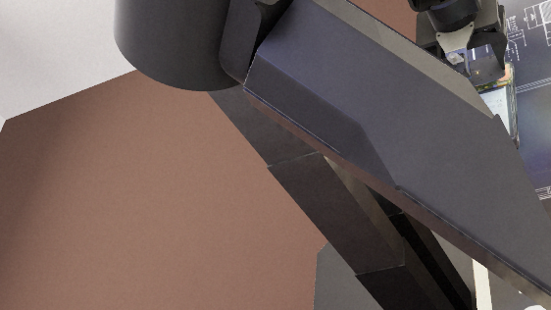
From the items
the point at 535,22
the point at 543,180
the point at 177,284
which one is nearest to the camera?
the point at 543,180

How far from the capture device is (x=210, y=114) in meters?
2.59

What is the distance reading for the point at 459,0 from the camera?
80.7cm

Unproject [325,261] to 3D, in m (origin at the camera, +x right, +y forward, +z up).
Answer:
(0.110, 1.552, -0.237)

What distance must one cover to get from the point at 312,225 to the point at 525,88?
1139mm

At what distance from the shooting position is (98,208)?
8.444 feet

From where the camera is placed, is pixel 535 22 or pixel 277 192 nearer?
pixel 535 22

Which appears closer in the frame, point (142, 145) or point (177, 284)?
point (177, 284)

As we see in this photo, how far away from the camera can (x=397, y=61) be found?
0.45 meters

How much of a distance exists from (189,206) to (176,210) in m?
0.05

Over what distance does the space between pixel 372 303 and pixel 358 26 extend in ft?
3.43

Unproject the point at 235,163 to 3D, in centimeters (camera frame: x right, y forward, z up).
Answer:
(-13.2, 233.3, -2.8)

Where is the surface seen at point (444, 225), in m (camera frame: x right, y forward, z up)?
(0.105, 0.431, -0.044)

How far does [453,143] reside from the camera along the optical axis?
432 millimetres

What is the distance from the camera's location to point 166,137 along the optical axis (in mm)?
2637

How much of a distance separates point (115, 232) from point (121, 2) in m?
2.02

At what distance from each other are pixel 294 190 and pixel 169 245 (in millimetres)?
1410

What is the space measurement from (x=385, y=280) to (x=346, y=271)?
46.4 cm

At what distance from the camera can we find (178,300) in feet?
6.78

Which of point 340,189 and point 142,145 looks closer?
point 340,189

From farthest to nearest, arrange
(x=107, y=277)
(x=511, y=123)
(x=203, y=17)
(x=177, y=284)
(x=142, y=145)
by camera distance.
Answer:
(x=142, y=145) > (x=107, y=277) > (x=177, y=284) > (x=511, y=123) > (x=203, y=17)

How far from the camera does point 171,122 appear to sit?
2.69 meters

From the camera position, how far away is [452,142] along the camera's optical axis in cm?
43.2
